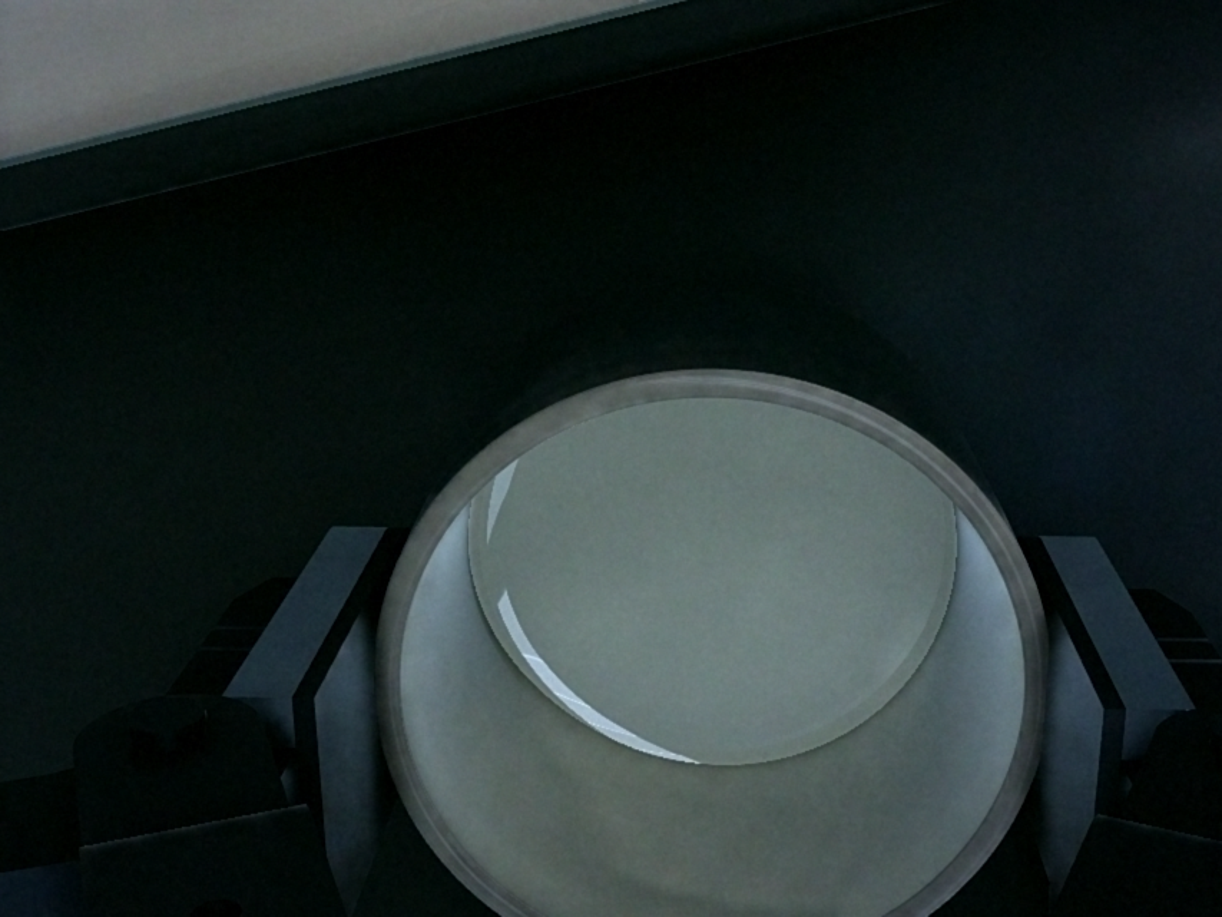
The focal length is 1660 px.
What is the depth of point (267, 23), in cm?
19.1
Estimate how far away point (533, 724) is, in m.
0.170
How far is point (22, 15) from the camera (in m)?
0.191
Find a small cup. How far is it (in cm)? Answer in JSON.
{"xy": [565, 666], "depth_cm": 17.5}
